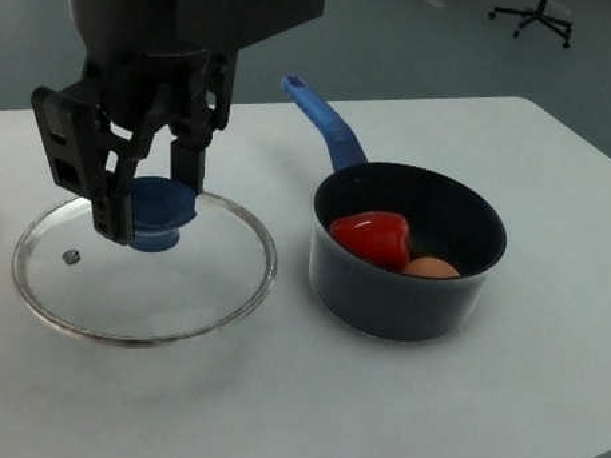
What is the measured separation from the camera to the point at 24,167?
63.5cm

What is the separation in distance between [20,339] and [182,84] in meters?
0.243

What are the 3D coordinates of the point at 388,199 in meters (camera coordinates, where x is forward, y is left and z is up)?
(0.601, -0.087, 0.030)

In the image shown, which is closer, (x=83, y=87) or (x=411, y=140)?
(x=83, y=87)

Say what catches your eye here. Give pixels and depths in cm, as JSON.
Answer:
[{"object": "clear glass pot lid", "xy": [202, 267], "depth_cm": 39.9}, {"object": "dark grey saucepan", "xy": [463, 239], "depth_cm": 57.7}]

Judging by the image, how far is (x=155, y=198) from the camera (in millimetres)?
415

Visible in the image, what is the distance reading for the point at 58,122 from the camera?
0.967ft

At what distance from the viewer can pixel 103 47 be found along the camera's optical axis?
0.299 m

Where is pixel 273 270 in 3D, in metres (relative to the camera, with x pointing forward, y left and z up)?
(0.423, 0.021, -0.030)

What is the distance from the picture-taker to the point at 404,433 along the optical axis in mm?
428

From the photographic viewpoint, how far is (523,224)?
677mm

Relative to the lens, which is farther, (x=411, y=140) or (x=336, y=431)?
(x=411, y=140)

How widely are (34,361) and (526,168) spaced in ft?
2.082

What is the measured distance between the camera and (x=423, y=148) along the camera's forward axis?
795mm

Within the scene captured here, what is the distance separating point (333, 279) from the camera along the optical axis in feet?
1.610

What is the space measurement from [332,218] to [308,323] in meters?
0.118

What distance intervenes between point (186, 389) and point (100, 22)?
0.854 feet

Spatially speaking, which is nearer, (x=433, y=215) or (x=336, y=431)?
(x=336, y=431)
